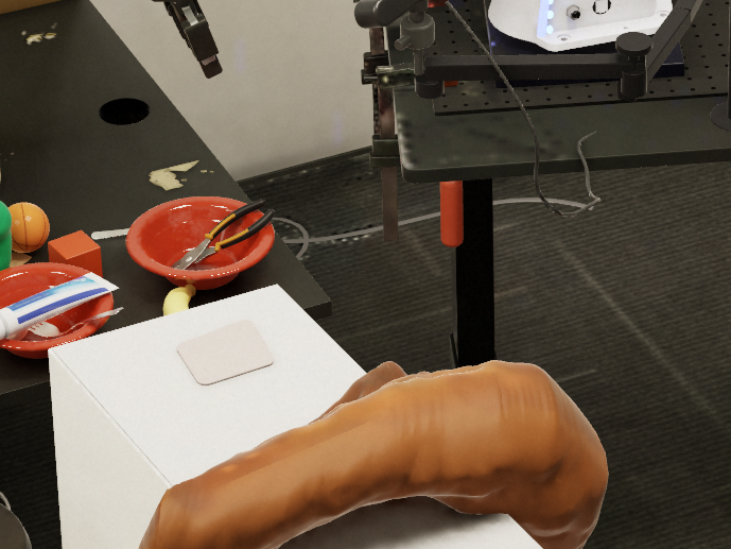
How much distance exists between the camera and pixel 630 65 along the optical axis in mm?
3688

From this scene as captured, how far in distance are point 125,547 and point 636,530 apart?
5.237 feet

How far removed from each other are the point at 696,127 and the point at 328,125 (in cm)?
171.0

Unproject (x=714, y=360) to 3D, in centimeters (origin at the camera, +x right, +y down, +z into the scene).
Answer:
(53.0, 13.0, 537.8)

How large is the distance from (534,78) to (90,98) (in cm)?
110.2

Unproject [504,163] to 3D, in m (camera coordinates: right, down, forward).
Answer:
(0.162, -0.130, 4.138)

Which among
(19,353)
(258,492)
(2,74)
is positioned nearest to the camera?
(258,492)

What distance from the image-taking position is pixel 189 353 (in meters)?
3.60

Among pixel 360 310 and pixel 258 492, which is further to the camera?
pixel 360 310

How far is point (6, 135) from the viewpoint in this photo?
459.7 centimetres

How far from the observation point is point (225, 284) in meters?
4.29

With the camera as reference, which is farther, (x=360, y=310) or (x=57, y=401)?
(x=360, y=310)

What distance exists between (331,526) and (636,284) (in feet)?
7.36

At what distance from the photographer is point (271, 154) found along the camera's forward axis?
5.82 metres

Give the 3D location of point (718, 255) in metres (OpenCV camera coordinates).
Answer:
(0.560, -0.030, 5.614)

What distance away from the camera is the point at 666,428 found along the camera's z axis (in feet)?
17.19

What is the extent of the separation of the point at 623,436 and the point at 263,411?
1772 millimetres

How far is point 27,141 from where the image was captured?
15.035 ft

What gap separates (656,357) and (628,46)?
1766 millimetres

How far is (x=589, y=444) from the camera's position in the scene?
3438 mm

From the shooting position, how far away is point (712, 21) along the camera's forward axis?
14.377 ft

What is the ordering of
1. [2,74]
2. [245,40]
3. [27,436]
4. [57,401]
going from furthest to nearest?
[245,40], [27,436], [2,74], [57,401]

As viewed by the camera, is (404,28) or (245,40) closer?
(404,28)
